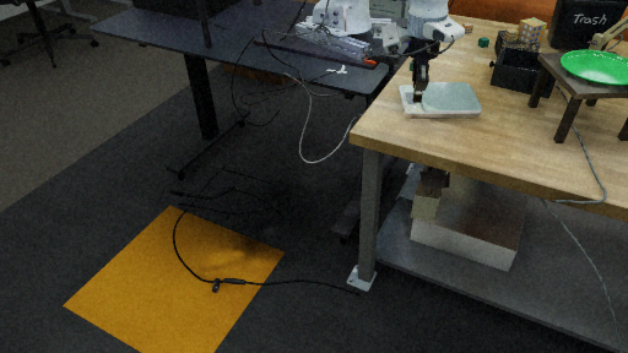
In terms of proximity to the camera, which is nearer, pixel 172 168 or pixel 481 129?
pixel 481 129

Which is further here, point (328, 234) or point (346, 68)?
point (328, 234)

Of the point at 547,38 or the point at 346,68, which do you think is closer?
the point at 346,68

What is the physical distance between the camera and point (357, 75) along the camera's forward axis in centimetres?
133.2

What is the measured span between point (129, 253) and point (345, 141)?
1169mm

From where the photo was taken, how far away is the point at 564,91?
1.239m

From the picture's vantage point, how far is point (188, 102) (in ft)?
8.608

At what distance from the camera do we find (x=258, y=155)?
2.216m

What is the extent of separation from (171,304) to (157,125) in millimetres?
1211

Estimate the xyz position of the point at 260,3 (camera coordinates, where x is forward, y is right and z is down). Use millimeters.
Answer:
(922, -114, -369)

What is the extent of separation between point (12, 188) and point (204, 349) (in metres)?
1.345

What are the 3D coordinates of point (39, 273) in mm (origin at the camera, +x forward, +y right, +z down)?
(1672, -1058, 376)

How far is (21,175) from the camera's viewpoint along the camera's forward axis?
2.126 metres

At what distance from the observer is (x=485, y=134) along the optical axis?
1087 millimetres

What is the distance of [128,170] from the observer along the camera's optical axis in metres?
2.138

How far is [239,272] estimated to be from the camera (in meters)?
1.658

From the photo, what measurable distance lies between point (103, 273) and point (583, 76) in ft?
5.539
